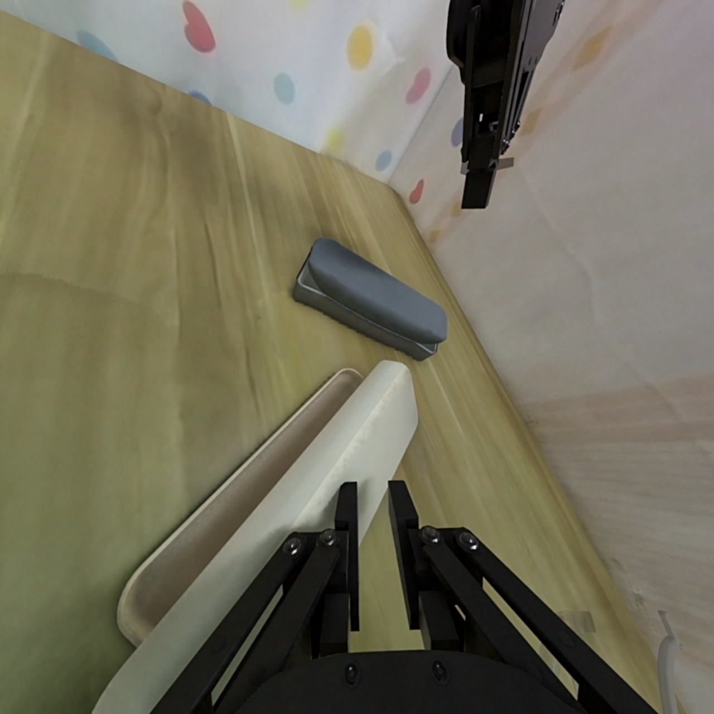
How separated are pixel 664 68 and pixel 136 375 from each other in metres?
0.47

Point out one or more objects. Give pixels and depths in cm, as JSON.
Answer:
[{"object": "grey glasses case", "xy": [327, 280], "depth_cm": 17.4}, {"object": "clear display rack", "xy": [665, 670], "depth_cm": 14.5}]

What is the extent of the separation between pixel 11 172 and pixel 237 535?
0.891 ft

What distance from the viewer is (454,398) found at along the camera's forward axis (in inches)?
9.53

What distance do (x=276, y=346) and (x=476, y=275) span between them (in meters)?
0.34

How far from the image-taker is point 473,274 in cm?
34.2

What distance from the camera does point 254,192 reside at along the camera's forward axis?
237mm

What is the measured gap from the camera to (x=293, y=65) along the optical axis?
0.30 m

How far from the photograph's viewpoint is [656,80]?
0.18 m

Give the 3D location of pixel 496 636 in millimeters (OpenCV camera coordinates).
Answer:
(27, 55, 41)

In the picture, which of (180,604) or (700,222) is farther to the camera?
(700,222)

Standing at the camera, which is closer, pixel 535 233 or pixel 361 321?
pixel 361 321

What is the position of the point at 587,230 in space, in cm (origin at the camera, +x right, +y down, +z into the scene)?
(25.4, -13.9, 22.8)

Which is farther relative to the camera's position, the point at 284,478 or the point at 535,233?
the point at 535,233

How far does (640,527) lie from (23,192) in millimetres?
591

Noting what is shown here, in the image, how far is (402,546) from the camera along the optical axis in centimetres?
6.5

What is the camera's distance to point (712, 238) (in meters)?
0.17

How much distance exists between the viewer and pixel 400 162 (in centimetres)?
40.7
